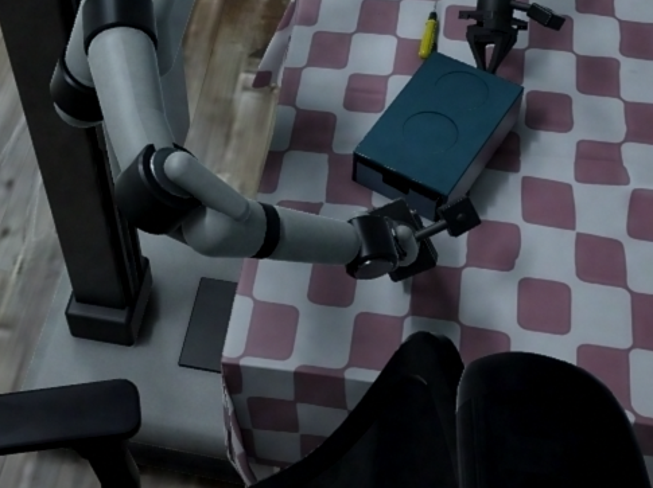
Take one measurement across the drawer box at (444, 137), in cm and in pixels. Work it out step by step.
True size ~ 16.2 cm
Opposite edges: (392, 101), (484, 166)
Apparent size = sqrt((484 - 392)**2 + (166 - 101)**2) = 113 px
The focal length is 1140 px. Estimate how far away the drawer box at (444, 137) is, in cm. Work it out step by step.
Depth = focal length * true size / apparent size = 1140 * 16.2 / 113 = 163.4 cm
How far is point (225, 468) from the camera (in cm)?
209.4
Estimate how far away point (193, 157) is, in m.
1.225
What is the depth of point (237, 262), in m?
2.276
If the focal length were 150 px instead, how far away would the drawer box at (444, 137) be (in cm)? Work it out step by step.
Depth = focal length * true size / apparent size = 150 * 16.2 / 113 = 21.5 cm
